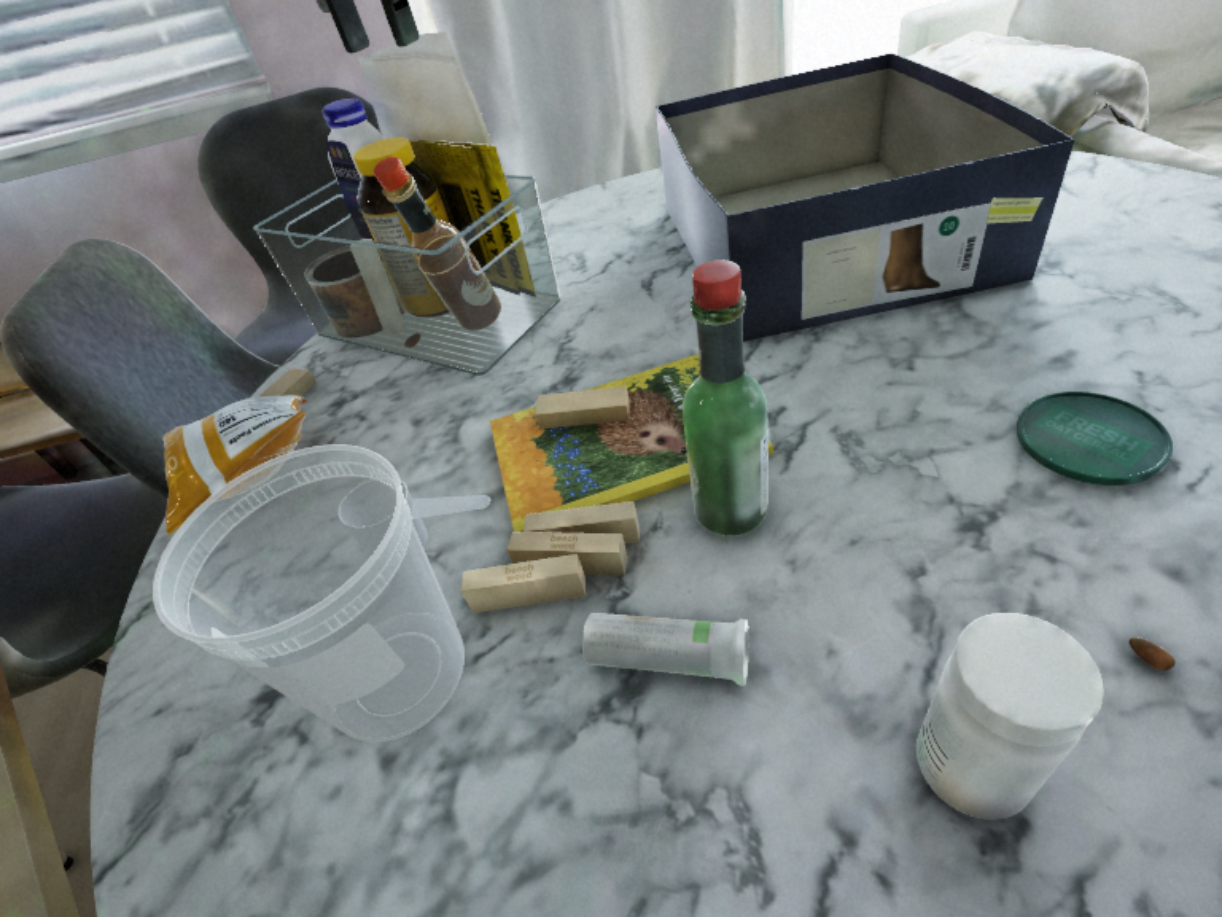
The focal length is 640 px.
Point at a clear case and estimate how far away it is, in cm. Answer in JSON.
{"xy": [508, 298], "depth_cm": 60.3}
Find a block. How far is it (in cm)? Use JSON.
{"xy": [527, 581], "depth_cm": 39.2}
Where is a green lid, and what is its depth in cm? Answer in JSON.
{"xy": [1125, 444], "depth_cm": 41.4}
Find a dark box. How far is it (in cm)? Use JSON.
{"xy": [754, 166], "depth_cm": 76.8}
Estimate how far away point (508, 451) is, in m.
0.506
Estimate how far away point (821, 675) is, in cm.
34.6
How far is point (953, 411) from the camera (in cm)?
46.8
